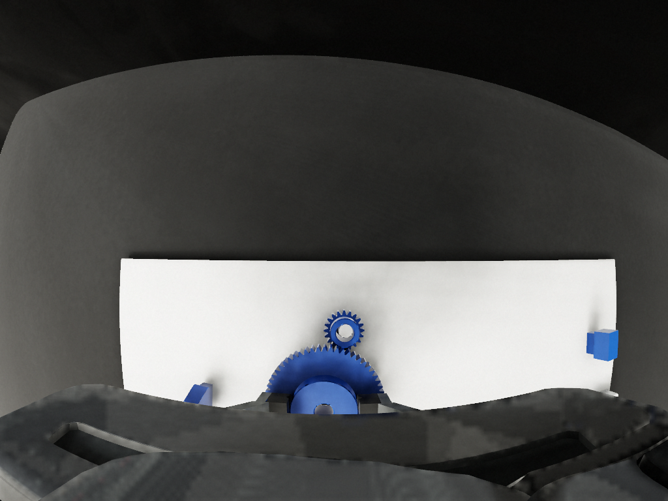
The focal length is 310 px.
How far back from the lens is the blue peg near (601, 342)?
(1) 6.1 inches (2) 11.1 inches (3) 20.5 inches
(1)
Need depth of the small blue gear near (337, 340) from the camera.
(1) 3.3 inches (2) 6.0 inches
(2)
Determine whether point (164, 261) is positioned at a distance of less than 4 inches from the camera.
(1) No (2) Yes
(1)
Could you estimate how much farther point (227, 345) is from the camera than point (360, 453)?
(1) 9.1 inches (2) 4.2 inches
(2)
